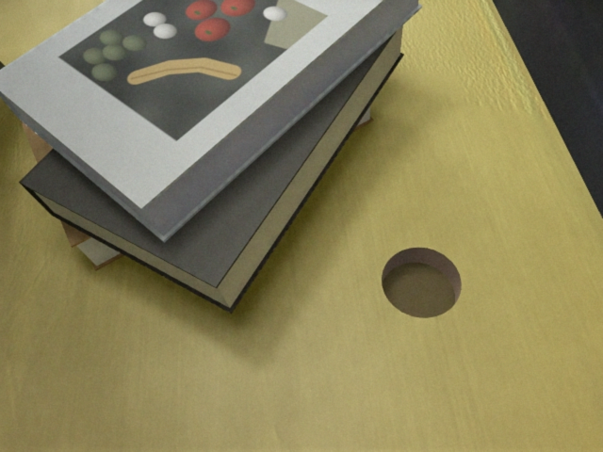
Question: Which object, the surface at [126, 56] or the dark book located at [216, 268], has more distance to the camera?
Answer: surface at [126, 56]

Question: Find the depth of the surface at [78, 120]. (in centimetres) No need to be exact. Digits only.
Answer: 30

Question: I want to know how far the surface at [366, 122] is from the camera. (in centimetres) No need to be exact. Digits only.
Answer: 43

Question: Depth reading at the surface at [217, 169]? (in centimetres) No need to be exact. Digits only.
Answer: 30

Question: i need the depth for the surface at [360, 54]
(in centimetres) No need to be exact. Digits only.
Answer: 35

